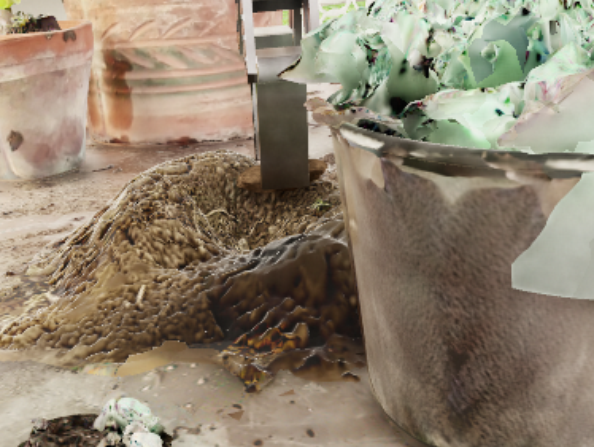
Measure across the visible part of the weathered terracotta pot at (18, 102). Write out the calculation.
Real size ~ 11.7 cm
Opposite edges: (13, 14), (13, 181)
Size in pixels = 181 - 14 = 167 px
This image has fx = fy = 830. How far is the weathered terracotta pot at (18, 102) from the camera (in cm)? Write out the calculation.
Distance = focal length * real size / size in pixels = 830 * 11.7 / 167 = 58.1 cm
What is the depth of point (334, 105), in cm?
27.1
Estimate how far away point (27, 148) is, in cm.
59.4
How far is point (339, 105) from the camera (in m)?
0.272
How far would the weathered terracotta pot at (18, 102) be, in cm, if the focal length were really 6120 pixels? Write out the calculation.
Distance = focal length * real size / size in pixels = 6120 * 11.7 / 167 = 428.8 cm
